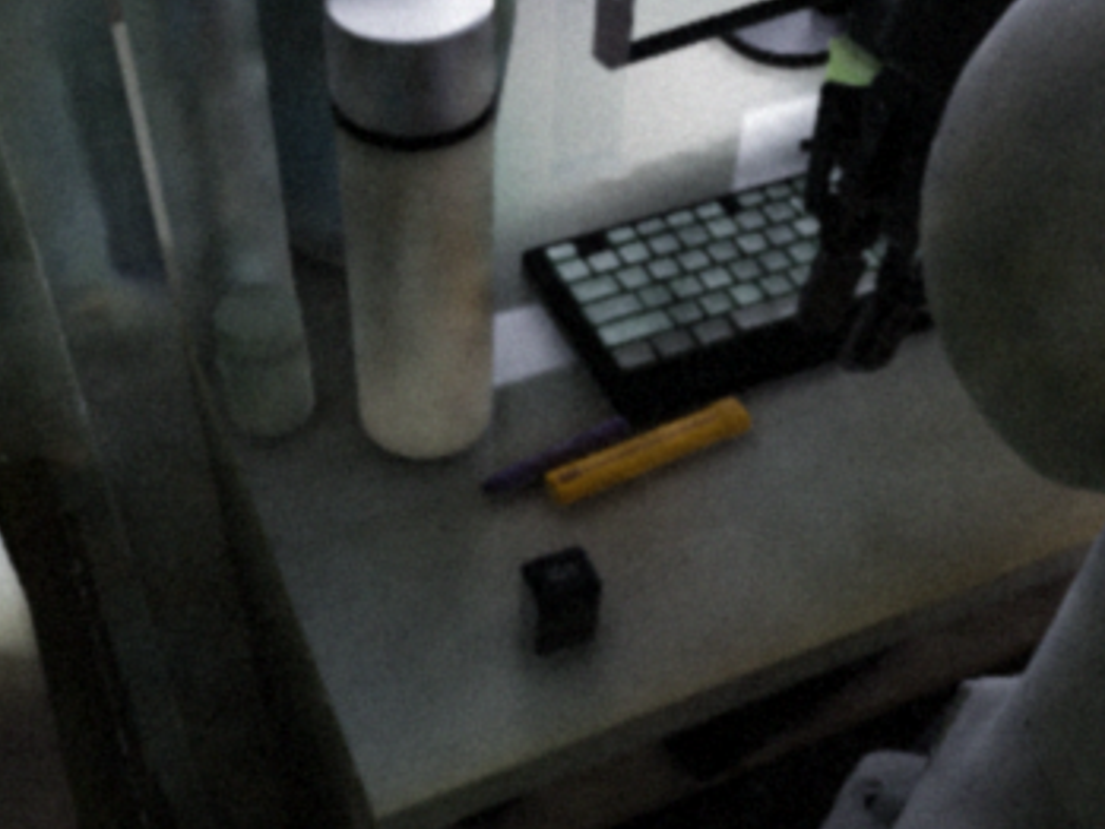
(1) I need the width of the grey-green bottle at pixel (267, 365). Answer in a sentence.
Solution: My estimate is 1.5 inches.
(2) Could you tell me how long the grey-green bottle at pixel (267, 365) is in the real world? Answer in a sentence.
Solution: It's about 2.9 inches long.
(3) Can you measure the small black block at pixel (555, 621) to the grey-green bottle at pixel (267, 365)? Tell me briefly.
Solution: Around 7.1 inches, point to point.
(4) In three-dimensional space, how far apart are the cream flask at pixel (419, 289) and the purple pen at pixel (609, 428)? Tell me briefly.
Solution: Somewhere around 5.2 inches.
